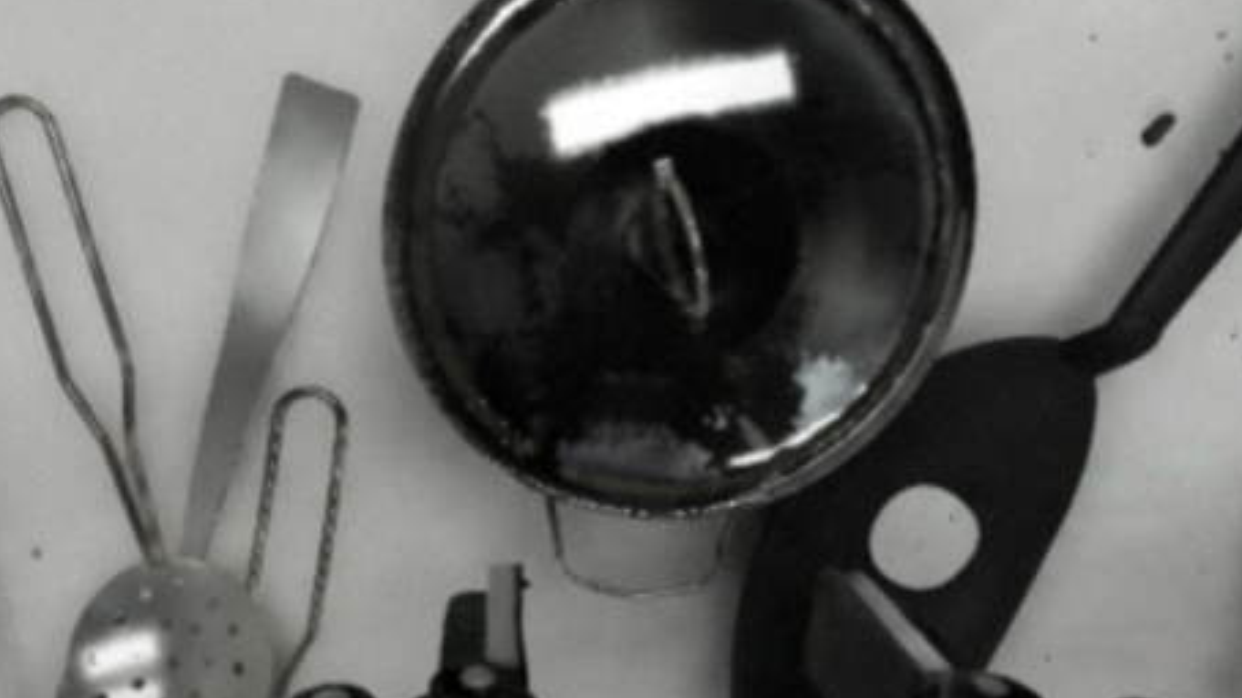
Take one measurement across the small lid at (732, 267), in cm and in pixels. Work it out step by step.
Real size ≈ 9.5 cm
Edges: (473, 8), (875, 410)
Size in the image = sqrt((875 - 473)^2 + (410 - 8)^2) = 569 px
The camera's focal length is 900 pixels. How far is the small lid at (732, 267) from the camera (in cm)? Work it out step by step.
Distance from the camera = focal length * real size / size in the image = 900 * 9.5 / 569 = 15.0 cm
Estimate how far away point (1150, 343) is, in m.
0.17
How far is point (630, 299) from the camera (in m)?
0.15
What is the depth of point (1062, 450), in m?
0.19
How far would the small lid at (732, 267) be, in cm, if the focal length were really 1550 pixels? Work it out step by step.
Distance from the camera = focal length * real size / size in the image = 1550 * 9.5 / 569 = 25.9 cm
